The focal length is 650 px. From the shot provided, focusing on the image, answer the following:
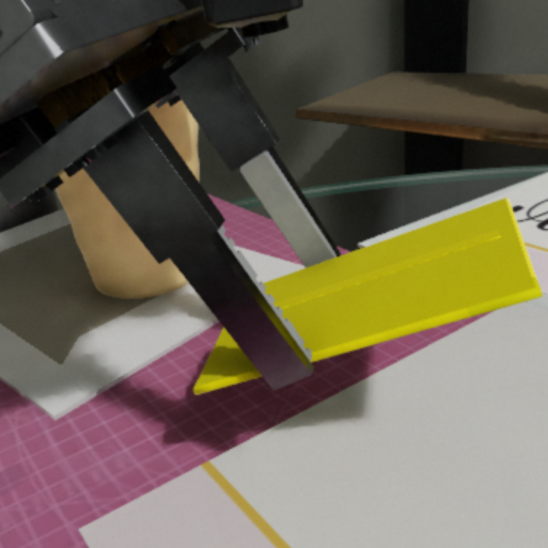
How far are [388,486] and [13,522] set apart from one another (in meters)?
0.12

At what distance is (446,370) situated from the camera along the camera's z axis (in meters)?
0.26

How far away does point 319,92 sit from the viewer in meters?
1.15

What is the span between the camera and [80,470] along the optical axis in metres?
0.22

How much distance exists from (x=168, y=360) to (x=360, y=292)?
0.12m

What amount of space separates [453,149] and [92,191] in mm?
802

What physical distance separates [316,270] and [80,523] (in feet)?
0.36

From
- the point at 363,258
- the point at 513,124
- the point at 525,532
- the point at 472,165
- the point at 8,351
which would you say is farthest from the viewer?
the point at 472,165

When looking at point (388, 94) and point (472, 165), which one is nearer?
point (388, 94)

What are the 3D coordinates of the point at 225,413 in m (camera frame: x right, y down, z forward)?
(-0.019, 0.053, 0.246)

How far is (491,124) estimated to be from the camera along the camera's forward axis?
69.1 cm

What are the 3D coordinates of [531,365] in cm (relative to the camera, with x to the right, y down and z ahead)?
(9.7, 3.5, 25.6)

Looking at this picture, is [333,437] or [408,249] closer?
[408,249]

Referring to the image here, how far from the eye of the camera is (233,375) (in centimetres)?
18.0

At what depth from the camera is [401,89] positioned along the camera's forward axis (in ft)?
2.94

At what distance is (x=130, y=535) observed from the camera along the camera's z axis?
0.19 m

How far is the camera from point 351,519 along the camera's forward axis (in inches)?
7.66
